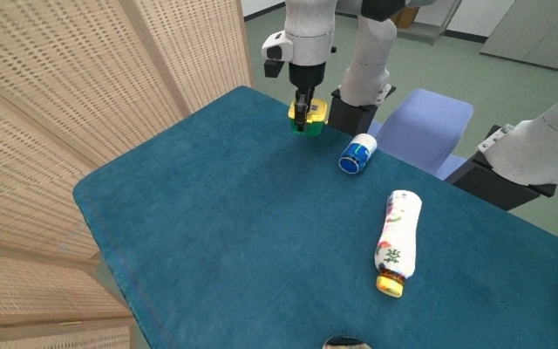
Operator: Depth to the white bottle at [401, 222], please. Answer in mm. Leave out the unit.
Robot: 388
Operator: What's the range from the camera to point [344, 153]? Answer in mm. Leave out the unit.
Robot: 513
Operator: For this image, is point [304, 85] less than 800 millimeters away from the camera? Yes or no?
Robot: Yes
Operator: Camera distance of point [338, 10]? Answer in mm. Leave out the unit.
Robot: 346
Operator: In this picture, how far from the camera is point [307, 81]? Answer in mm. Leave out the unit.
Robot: 378
